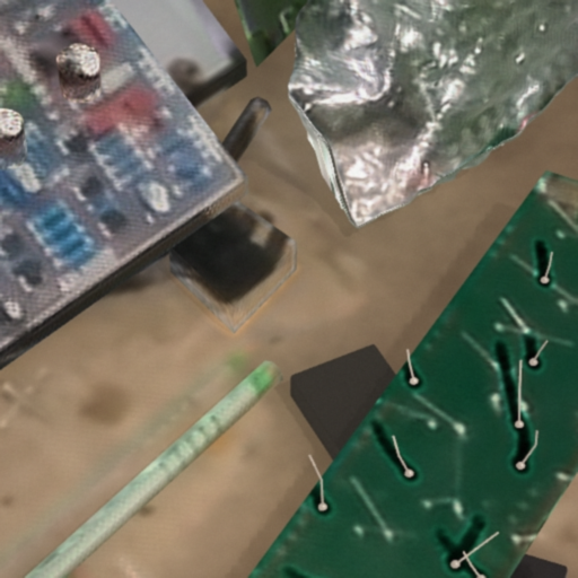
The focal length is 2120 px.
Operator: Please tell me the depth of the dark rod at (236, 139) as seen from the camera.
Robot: 23.1 inches
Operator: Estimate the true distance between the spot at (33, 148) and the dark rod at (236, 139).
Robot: 2.5 inches
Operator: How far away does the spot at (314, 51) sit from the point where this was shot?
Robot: 22.1 inches
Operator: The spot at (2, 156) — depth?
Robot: 21.2 inches
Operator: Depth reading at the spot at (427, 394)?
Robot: 20.0 inches
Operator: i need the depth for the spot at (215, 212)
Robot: 21.2 inches
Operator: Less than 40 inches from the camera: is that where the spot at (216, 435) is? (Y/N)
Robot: Y
